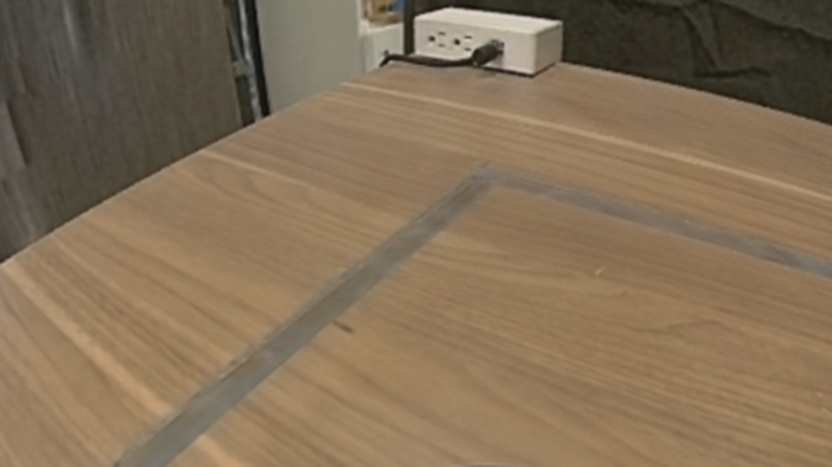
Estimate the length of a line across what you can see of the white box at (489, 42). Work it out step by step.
Real span ~ 15.3 cm
Endpoints: (415, 36), (562, 48)
Apparent span = sqrt((562 - 415)**2 + (48 - 36)**2) = 147 px
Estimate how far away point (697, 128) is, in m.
0.454
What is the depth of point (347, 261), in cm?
29.9
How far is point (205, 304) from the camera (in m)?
0.268
